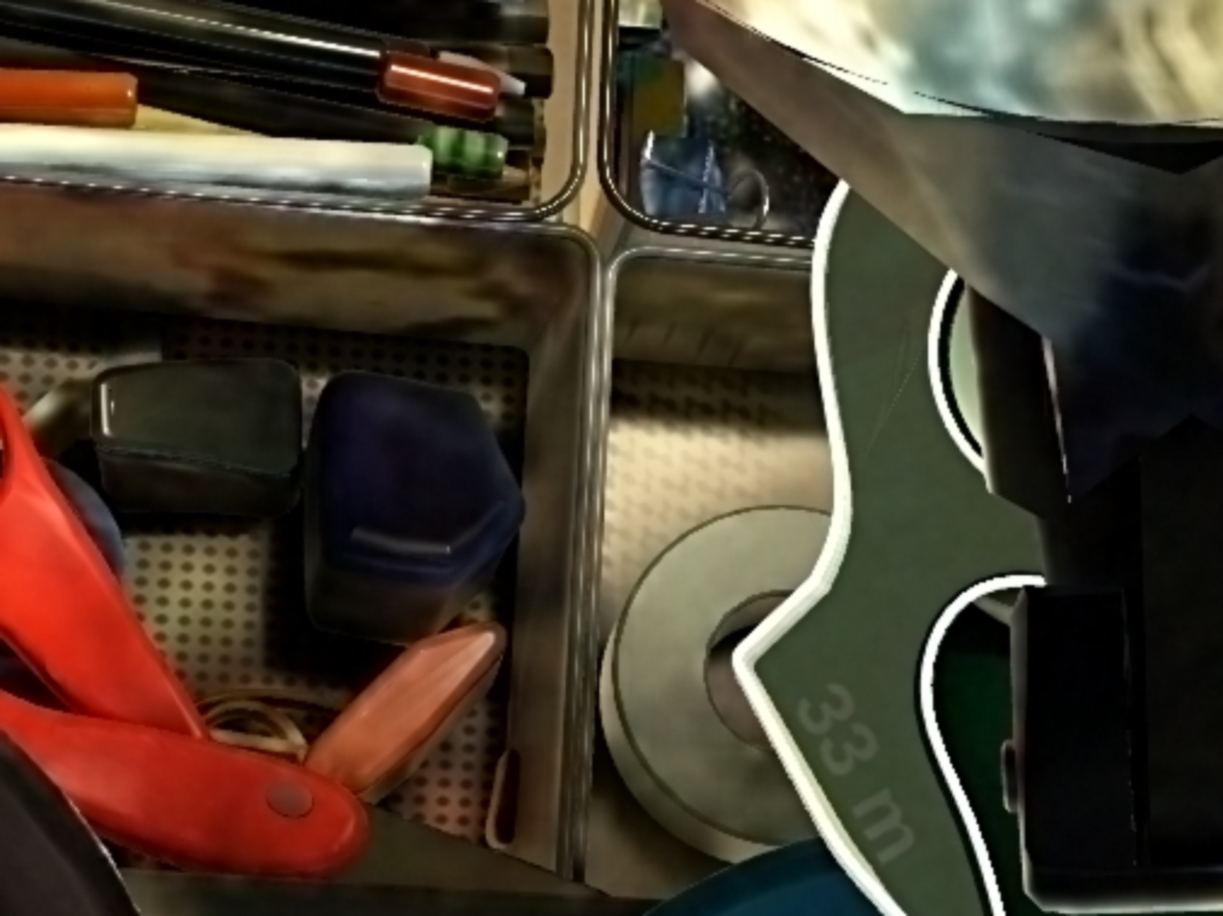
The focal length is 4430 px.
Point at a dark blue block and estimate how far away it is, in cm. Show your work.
Location: (371, 511)
Edge pixels: (383, 642), (435, 384)
Size in pixels = √((435 − 383)² + (642 − 384)²) = 263 px
True size ≈ 4.3 cm
Depth = focal length × true size ÷ size in pixels = 4430 × 4.3 ÷ 263 = 72.4 cm
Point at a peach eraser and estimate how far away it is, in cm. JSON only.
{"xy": [373, 721], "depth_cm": 69.1}
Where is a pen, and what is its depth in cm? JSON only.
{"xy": [93, 6], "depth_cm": 70.6}
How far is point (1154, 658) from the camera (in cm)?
31.0
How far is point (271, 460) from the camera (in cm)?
70.5
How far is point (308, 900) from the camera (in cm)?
50.2
